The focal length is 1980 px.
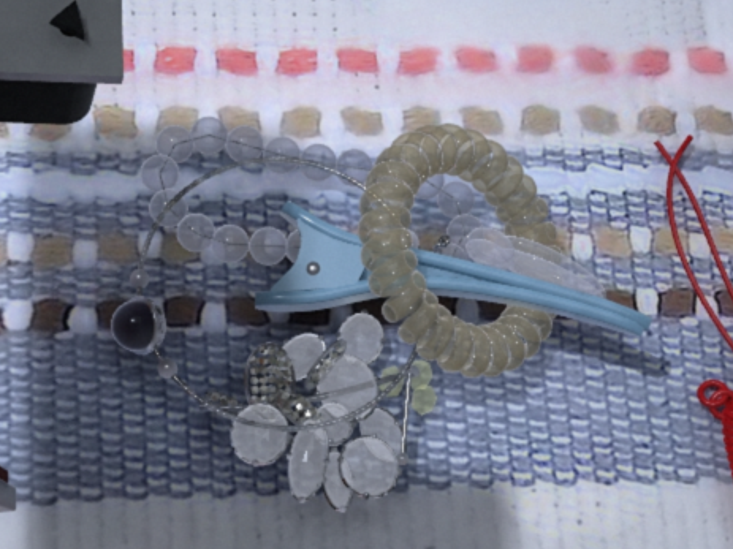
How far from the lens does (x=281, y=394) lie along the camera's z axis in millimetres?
387

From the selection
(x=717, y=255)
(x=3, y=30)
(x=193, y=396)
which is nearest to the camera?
(x=3, y=30)

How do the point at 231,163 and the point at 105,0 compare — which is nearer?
the point at 105,0

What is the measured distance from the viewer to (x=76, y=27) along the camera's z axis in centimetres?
20.5

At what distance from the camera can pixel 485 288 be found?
389 millimetres

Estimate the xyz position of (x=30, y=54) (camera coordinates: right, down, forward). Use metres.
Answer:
(-0.035, -0.023, 0.205)

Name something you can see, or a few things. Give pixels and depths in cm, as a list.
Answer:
- blue hair clip (567, 288): 39.0 cm
- flower-shaped brooch (352, 475): 38.2 cm
- beige coil ring (385, 181): 39.4 cm
- silver chain (133, 333): 37.9 cm
- translucent bead bracelet (212, 128): 40.4 cm

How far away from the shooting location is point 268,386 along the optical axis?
38.9cm

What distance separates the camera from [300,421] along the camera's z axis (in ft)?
1.268

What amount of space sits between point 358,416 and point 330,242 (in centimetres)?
3.5

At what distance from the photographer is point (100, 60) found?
20.7 centimetres

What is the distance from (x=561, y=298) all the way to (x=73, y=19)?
7.83 inches

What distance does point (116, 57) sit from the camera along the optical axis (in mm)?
207

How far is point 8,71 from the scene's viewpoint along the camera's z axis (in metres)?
0.204

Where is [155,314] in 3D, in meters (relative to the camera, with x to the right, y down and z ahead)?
(-0.041, 0.008, 0.381)

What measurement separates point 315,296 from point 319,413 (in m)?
0.023

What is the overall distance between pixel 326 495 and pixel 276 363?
1.10 inches

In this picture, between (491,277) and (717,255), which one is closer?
(491,277)
